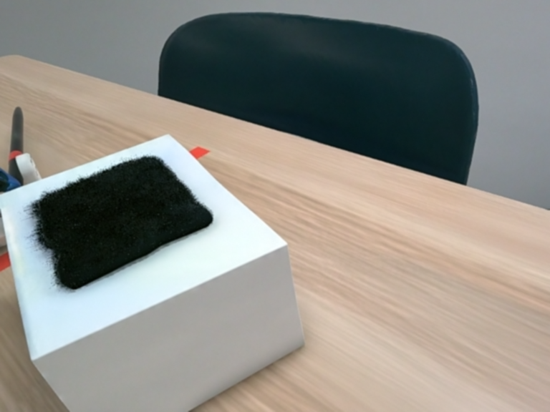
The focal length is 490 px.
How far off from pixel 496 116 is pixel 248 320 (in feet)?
3.730

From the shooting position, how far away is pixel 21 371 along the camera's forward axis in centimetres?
28.2

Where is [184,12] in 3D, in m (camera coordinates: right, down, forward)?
(-0.201, -0.430, 1.083)

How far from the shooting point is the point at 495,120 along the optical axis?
1194 mm

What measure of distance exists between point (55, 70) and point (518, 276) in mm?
753

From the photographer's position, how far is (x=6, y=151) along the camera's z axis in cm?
54.7

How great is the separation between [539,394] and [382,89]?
32.1 cm

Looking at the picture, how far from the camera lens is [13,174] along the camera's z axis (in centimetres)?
38.5

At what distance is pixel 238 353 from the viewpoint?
0.241m

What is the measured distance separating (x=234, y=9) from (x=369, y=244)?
89.0 centimetres

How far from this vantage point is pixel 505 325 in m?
0.259

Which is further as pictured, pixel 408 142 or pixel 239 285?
pixel 408 142

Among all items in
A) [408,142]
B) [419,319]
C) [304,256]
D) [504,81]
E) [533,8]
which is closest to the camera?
[419,319]

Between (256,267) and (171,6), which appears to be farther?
(171,6)

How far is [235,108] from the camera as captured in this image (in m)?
0.626

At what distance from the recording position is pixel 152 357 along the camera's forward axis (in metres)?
0.211

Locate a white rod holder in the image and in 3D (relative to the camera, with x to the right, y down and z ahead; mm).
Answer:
[30,169], at (-190, -28, 378)

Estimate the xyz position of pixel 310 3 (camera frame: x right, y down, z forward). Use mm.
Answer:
(77, -439, 1059)
